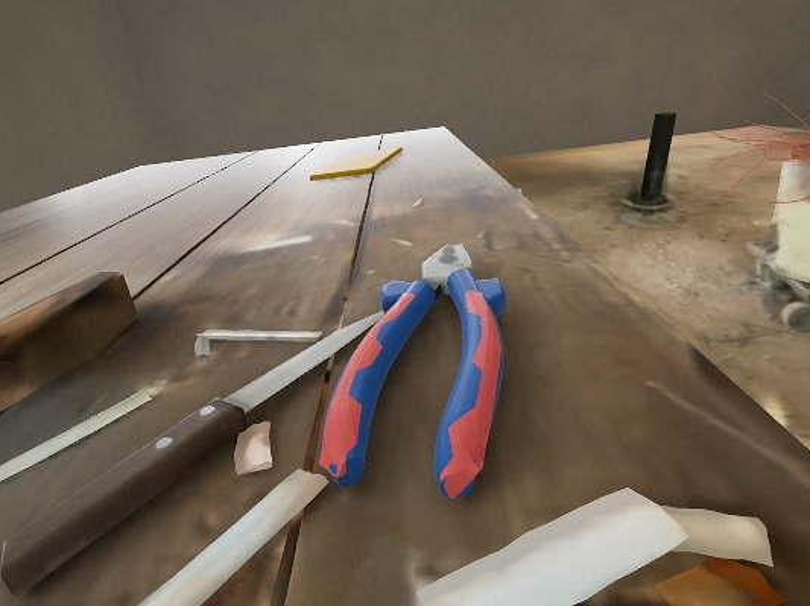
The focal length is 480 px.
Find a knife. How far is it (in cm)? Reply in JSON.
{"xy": [67, 517], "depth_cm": 13.7}
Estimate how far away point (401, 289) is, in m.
0.249
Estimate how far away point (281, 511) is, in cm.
14.1
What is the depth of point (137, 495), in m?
0.151
